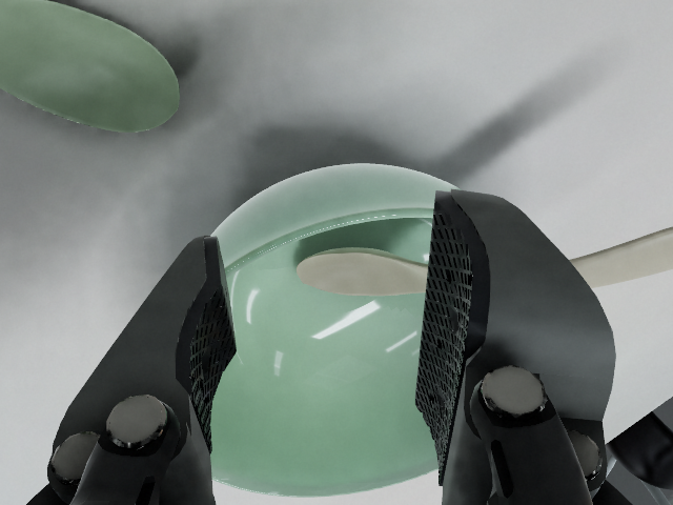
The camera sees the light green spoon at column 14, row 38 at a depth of 7.5 in.
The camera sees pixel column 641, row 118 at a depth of 10.4 in.
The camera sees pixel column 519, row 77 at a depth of 9.5 in.
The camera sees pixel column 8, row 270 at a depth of 9.9 in.
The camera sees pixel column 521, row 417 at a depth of 3.0 in.
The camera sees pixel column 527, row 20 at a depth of 8.9 in.
